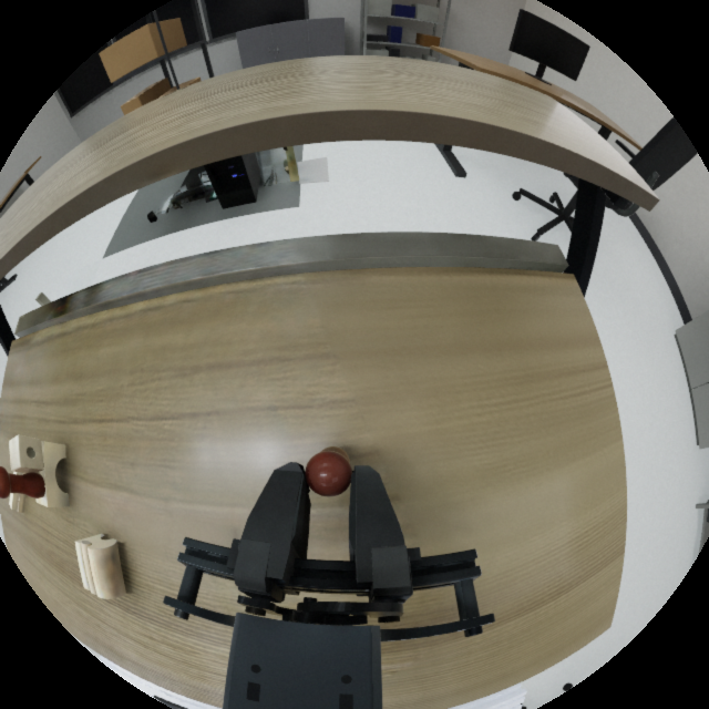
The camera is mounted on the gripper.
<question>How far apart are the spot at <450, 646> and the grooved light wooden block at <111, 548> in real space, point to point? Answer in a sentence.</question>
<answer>The distance separating the spot at <450, 646> and the grooved light wooden block at <111, 548> is roughly 26.7 cm.</answer>
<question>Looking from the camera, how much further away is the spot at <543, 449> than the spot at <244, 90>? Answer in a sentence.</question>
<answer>The distance from the camera to the spot at <543, 449> exceeds that to the spot at <244, 90> by 6.2 cm.</answer>
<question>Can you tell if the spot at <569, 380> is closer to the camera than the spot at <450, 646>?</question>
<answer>no</answer>
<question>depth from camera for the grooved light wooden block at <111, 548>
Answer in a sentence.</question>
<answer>Measured from the camera, the grooved light wooden block at <111, 548> is 11.3 cm away.</answer>
